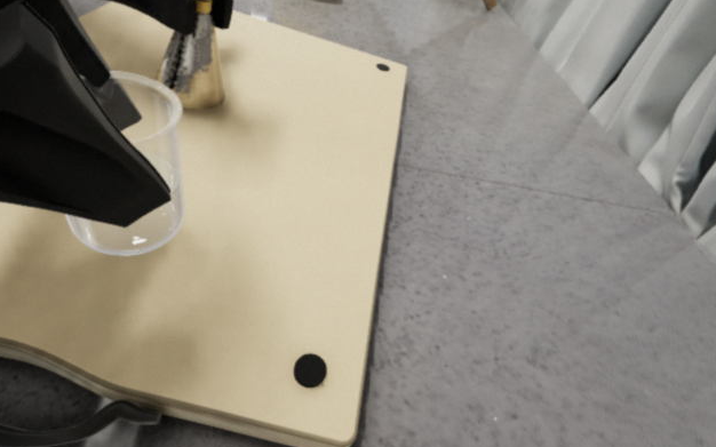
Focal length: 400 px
Please tell me the depth of the surface at column 205, row 351 as seen from the camera.
(A) 16.4 cm
(B) 3.3 cm
(C) 5.7 cm
(D) 9.7 cm
(A)

If you stretched a string from the surface at column 205, row 351 straight to the surface at column 325, row 280, how long would it be?
(A) 2.6 cm
(B) 6.6 cm
(C) 4.1 cm
(D) 10.4 cm
(B)

depth of the surface at column 40, row 1
(A) 22.7 cm
(B) 13.0 cm
(C) 39.8 cm
(B)

For this image, is the surface at column 374, row 108 less than 17 cm away from the camera?
(A) Yes
(B) No
(B)

How far into the scene is the surface at column 325, row 280, counting from the camera?
(A) 30.9 cm
(B) 20.5 cm
(C) 13.5 cm
(B)

Between the surface at column 572, row 274 and the surface at column 507, row 144, how much farther out is the latter?
(A) 11.0 cm
(B) 16.1 cm
(A)

